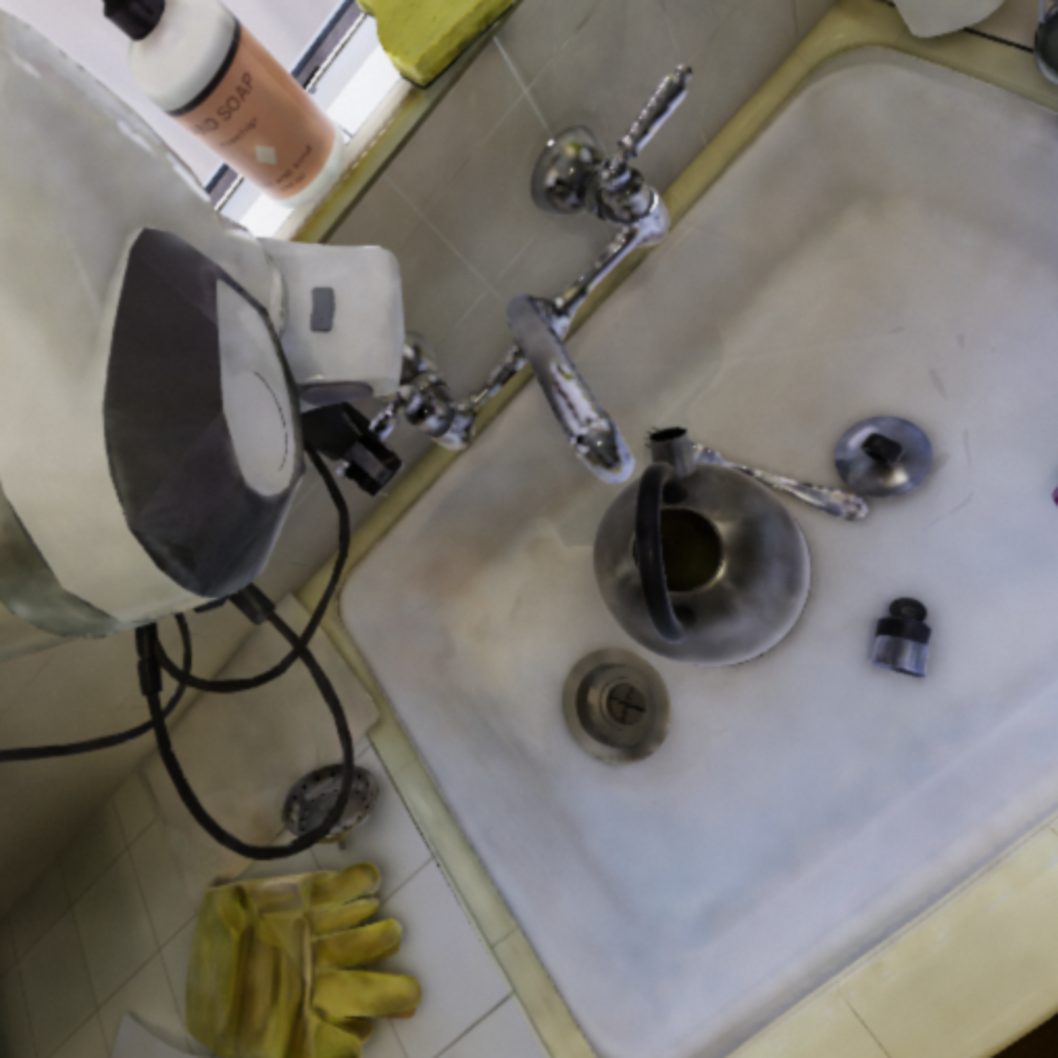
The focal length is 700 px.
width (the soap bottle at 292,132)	0.067m
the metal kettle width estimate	0.192m
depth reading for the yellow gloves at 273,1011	0.574m
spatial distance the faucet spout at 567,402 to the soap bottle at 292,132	0.233m
